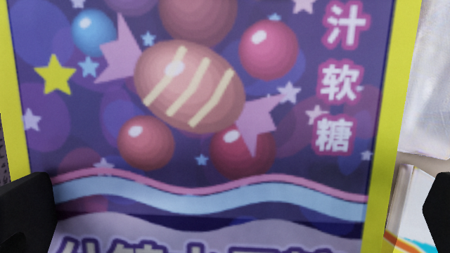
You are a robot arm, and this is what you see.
In the image from the wrist camera, what shift lines the gripper up on the spot at pixel [76, 91]?
Answer:
40 mm left, 26 mm up
For alignment with the spot at pixel [377, 54], what lateral step should the arm take?
Answer:
29 mm right
how much further does the gripper need to advance to be level with the spot at pixel [377, 54]
Answer:
6 mm
For alignment with the spot at pixel [203, 89], how should the TCP move across and up or down in its own frame?
Answer:
10 mm left, 27 mm up
How deep is the spot at pixel [203, 89] relative to the fingertips, in the gripper's pointing direction?
Answer:
5 mm
